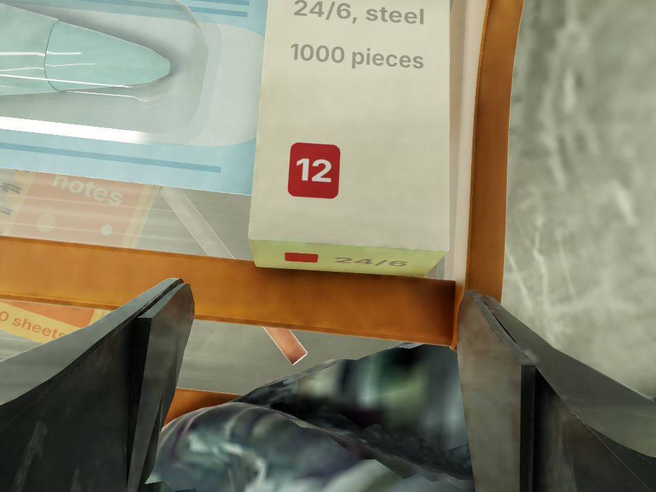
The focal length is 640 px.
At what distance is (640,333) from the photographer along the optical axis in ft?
1.139

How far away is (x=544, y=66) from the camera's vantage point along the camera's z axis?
38.5 centimetres

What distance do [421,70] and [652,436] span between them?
12.7 centimetres

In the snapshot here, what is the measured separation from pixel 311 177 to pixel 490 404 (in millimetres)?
77

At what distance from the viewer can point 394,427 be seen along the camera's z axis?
27.7cm

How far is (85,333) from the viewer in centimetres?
10.6

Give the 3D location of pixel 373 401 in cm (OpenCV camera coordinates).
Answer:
(2.0, 6.8, 27.8)

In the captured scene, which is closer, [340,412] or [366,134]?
[366,134]

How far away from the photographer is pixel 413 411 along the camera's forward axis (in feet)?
0.916

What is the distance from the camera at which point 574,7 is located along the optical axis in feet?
1.294

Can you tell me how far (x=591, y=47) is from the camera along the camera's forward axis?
0.388m

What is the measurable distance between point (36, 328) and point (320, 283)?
7.71 inches

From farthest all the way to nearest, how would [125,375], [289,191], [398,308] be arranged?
[398,308], [289,191], [125,375]

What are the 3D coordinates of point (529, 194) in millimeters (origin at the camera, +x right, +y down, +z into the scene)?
(115, -29, 366)

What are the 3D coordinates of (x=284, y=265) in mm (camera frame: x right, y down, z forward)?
(-13, 6, 190)

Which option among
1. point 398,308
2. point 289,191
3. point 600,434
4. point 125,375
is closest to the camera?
point 600,434

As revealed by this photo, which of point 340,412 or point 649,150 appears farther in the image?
point 649,150

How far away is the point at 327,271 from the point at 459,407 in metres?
0.124

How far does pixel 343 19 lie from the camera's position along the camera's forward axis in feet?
0.590

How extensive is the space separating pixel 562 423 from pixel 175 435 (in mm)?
224

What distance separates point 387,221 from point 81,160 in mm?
106

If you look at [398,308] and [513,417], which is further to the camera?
[398,308]

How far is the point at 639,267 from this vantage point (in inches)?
14.00
